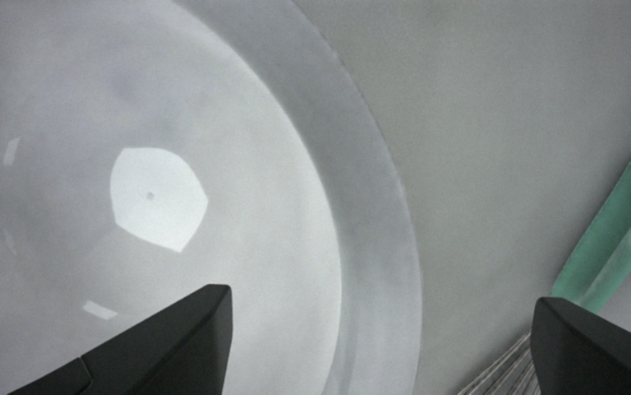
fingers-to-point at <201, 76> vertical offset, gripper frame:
Up 17 millimetres.
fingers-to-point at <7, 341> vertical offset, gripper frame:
Down 87 millimetres.
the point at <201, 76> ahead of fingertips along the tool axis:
155 millimetres.
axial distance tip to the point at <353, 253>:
41 millimetres.
